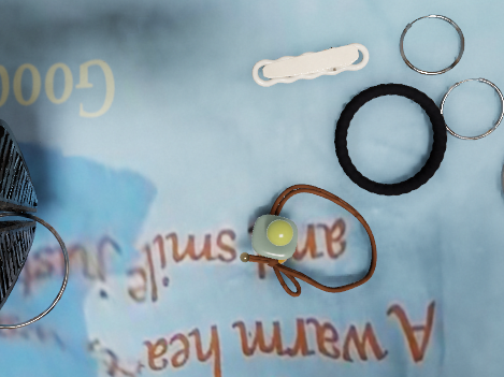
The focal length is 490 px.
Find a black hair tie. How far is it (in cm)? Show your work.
Position in the image: (341, 154)
Endpoints: (334, 139), (447, 139)
Apparent span = 447 - 334 = 113 px
True span ~ 5.5 cm
Depth = focal length * true span / apparent span = 490 * 5.5 / 113 = 23.8 cm
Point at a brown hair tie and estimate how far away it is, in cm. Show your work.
Position in the image: (272, 245)
Endpoints: (268, 213), (366, 282)
Apparent span = sqrt((366 - 268)**2 + (282 - 213)**2) = 120 px
True span ~ 5.8 cm
Depth = focal length * true span / apparent span = 490 * 5.8 / 120 = 23.7 cm
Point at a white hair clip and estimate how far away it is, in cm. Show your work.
Position in the image: (306, 69)
Endpoints: (252, 75), (368, 54)
Apparent span = sqrt((368 - 252)**2 + (75 - 54)**2) = 118 px
True span ~ 5.8 cm
Depth = focal length * true span / apparent span = 490 * 5.8 / 118 = 24.1 cm
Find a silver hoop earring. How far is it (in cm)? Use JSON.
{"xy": [0, 215], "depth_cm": 19.7}
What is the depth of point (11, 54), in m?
0.244
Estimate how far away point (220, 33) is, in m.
0.250
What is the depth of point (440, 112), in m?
0.241
